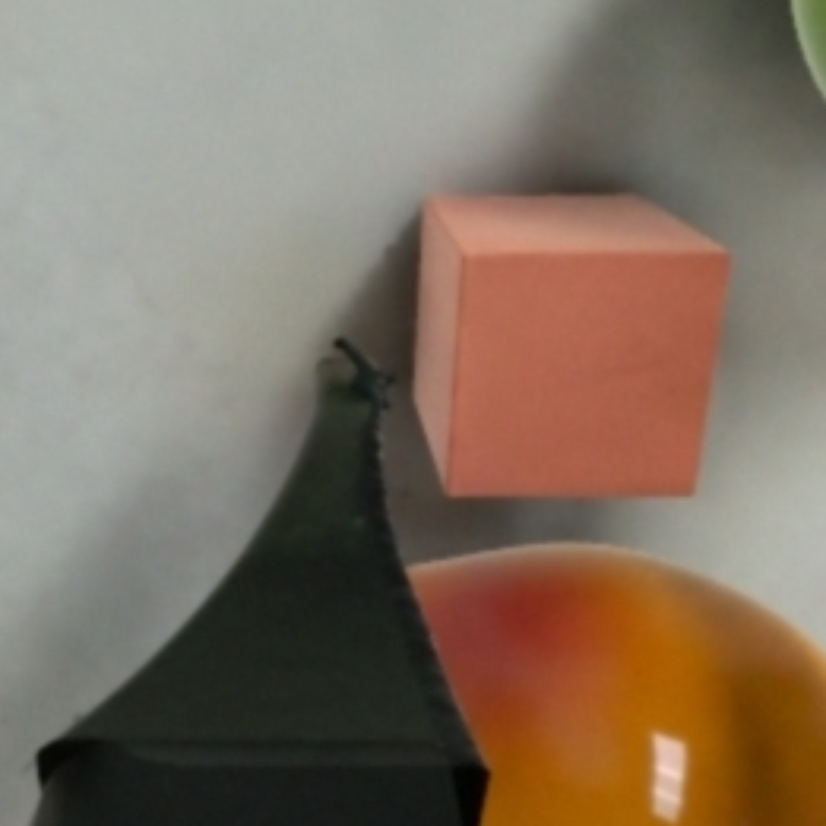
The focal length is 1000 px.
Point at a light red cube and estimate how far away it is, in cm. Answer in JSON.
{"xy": [539, 292], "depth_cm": 12.7}
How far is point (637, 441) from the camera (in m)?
0.13
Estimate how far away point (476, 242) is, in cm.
13.1
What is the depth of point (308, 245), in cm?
16.2
